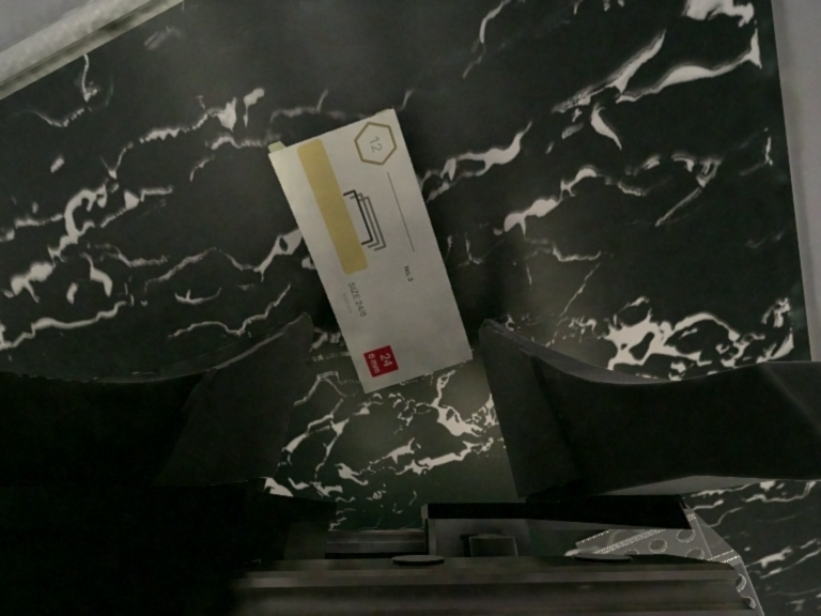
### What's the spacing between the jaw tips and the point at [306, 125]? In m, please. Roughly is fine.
0.10 m

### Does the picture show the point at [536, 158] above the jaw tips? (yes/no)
yes

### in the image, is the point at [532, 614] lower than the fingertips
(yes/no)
yes

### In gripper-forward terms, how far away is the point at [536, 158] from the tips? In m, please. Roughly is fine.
0.06 m

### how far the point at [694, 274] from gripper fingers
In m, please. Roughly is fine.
0.16 m

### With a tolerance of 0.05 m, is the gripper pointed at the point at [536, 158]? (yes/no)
no

